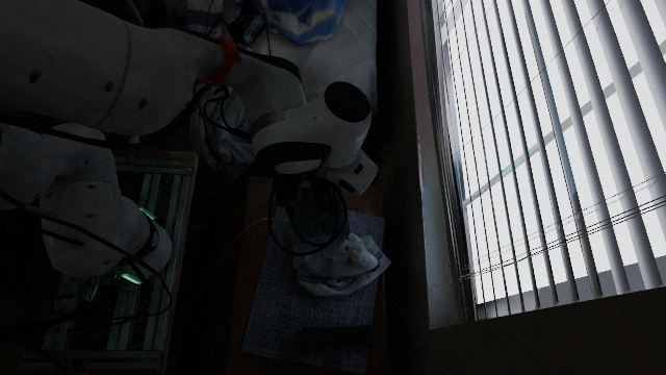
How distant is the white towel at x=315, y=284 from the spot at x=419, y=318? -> roughly 294 mm
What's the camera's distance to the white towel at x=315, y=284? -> roughly 1078 mm
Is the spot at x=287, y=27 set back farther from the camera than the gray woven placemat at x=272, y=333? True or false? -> true
